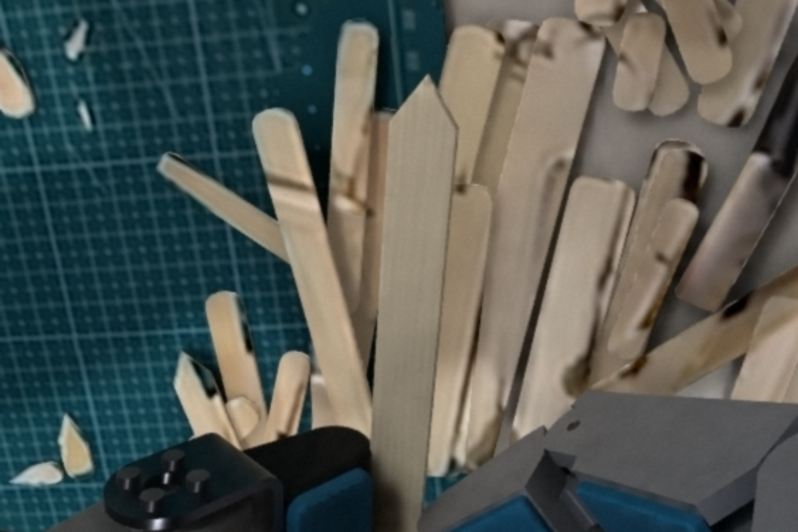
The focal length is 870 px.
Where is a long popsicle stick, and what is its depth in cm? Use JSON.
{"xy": [406, 423], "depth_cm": 16.5}
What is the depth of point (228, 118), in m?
0.230
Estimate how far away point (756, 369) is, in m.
0.235
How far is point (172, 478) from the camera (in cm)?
14.8
